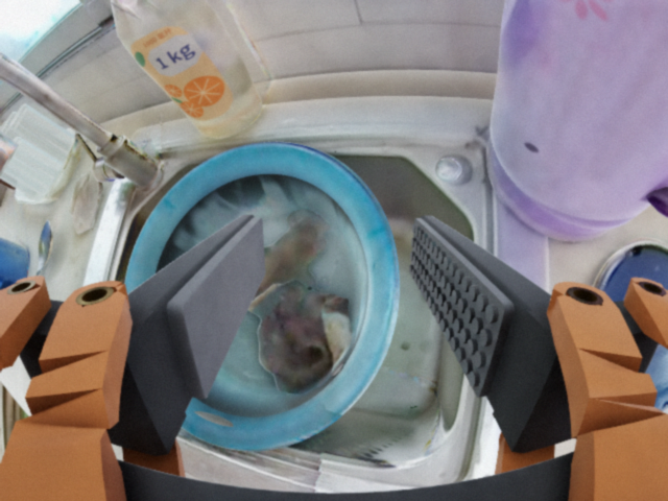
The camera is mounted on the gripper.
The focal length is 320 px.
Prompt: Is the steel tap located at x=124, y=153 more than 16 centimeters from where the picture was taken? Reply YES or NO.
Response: YES.

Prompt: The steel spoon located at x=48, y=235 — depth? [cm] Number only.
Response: 40.0

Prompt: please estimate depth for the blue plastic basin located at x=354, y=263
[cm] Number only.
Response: 36.5

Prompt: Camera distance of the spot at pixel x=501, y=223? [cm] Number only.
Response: 25.4

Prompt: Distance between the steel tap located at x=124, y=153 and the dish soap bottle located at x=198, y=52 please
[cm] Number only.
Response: 16.3

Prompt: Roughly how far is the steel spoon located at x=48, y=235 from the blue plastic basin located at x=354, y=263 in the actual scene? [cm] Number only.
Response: 51.2

